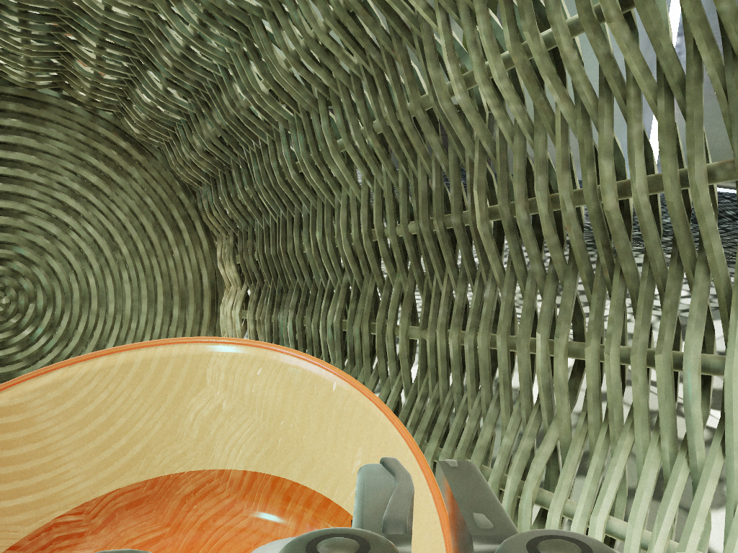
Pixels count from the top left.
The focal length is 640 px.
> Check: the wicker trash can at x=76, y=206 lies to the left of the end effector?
Yes.
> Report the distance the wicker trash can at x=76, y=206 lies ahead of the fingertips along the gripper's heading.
Around 16.4 centimeters forward.
